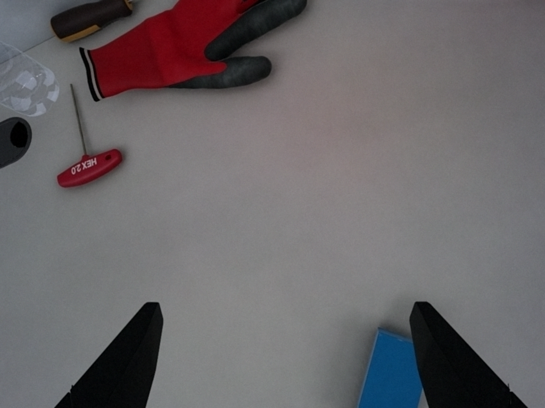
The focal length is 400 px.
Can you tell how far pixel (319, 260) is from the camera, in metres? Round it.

0.37 m

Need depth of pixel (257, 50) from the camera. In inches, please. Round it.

17 in

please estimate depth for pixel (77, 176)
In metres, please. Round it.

0.43 m

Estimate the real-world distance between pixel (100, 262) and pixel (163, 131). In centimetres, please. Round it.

16 cm

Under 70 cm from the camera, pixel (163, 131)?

Yes

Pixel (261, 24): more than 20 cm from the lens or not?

Yes

